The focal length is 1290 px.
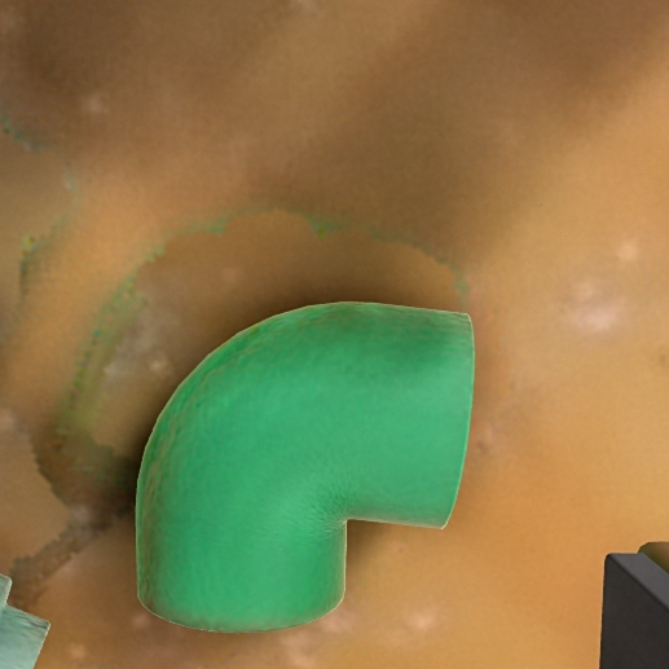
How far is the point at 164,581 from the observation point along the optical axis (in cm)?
15.8

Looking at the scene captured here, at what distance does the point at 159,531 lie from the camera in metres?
0.157

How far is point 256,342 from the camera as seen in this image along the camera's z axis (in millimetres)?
157

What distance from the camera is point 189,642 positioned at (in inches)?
7.31

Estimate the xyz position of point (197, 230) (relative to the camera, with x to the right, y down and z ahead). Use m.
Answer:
(-0.018, -0.014, 0.174)

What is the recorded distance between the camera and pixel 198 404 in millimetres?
156

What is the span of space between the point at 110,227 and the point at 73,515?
4.1cm

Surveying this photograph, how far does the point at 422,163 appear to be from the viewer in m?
0.173

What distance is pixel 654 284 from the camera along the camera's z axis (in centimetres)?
17.7

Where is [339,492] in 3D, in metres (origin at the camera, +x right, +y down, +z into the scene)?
(0.001, 0.019, 0.154)

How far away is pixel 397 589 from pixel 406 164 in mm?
60

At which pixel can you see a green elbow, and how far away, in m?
(342, 440), 0.151 m

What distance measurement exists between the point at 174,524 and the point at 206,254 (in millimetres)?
39

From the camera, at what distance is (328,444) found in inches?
5.94

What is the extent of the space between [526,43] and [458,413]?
0.051 metres
